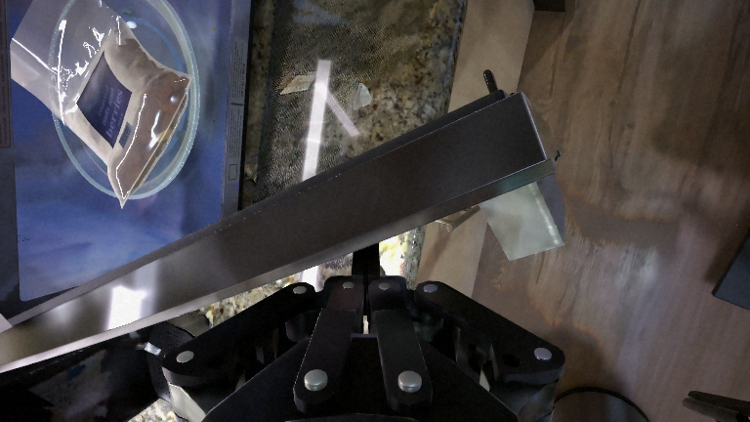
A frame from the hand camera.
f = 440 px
- TCP-closest the spot at pixel (35, 254) or the spot at pixel (5, 252): The spot at pixel (5, 252)
- the spot at pixel (4, 60) from fingertips, gripper axes: Left: 236 mm, up: 82 mm, forward: 106 mm
